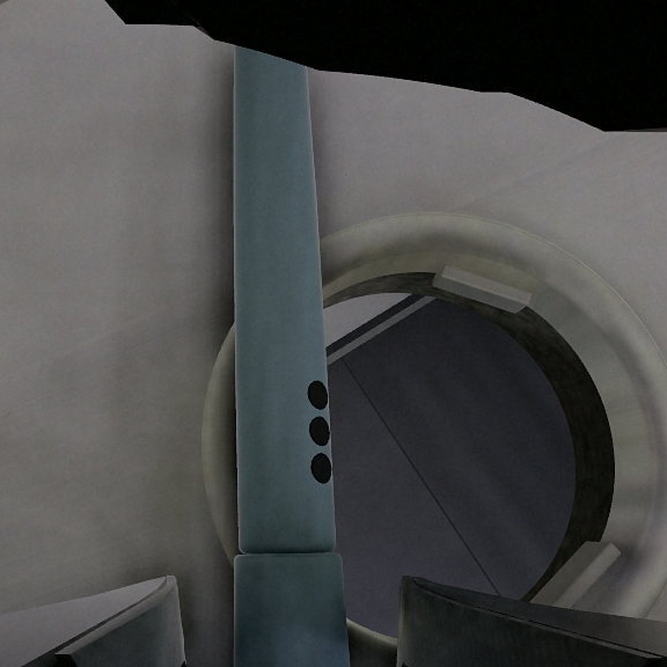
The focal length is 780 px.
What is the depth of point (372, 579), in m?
0.826
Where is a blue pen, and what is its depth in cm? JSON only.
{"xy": [280, 482], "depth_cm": 9.4}
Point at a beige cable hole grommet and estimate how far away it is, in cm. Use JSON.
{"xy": [603, 571], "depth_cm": 10.8}
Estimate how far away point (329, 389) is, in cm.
87.3
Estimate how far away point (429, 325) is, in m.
0.892
